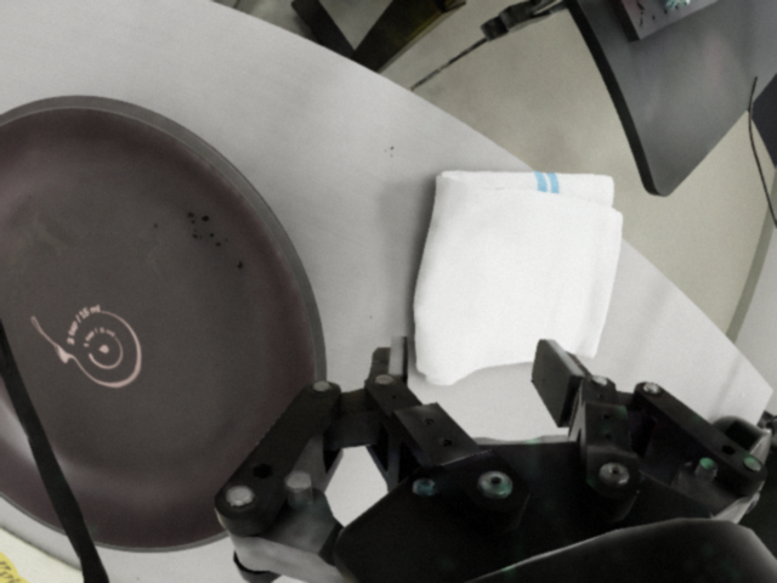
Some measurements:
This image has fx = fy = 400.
### With depth held fixed, what translation aligns the gripper with the spot at pixel (679, 22)? Roughly is fine.
Right: 25 cm; up: 26 cm.

### Distance the end effector must still advance to come level with the white dish cloth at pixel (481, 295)? Roughly is fine.
About 11 cm.

### What move do the gripper fingers need, in their own frame, to reach the spot at pixel (202, 208)? Roughly is fine.
Left: 15 cm; up: 6 cm; forward: 7 cm.

